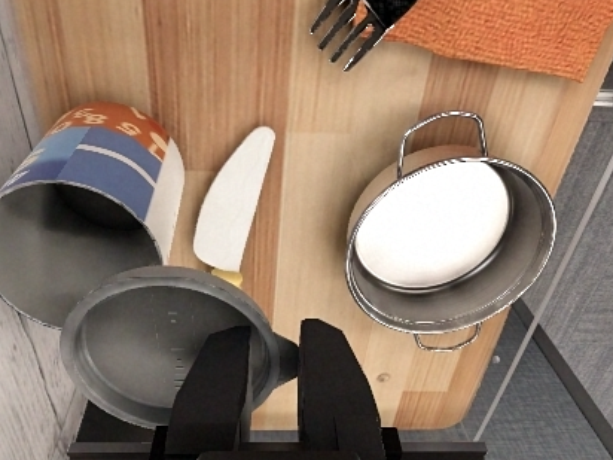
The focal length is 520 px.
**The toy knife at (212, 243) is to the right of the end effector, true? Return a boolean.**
False

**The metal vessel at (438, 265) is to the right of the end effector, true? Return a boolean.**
True

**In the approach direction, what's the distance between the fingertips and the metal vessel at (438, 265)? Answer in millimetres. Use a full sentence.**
Measured along the approach axis, the fingertips are short of the metal vessel at (438, 265) by 118 millimetres.

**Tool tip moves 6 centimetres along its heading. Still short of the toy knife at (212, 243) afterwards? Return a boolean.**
True

